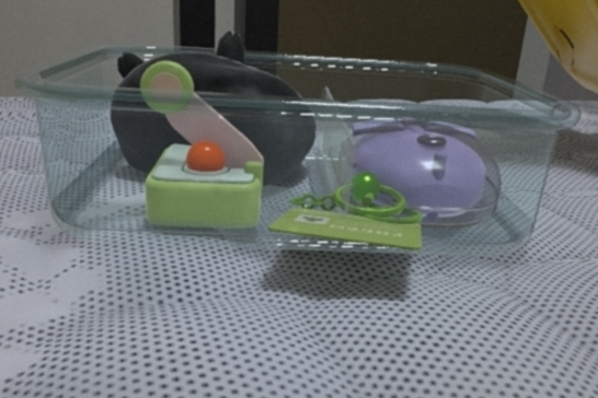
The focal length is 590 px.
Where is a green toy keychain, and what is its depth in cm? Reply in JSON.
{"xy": [378, 231], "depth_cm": 18.2}
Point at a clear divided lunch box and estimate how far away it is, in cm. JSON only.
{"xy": [83, 153], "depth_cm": 18.2}
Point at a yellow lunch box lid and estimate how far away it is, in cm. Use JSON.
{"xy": [576, 4], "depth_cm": 33.2}
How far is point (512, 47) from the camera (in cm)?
187.1
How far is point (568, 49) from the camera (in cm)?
40.2
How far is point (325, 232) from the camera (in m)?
0.173
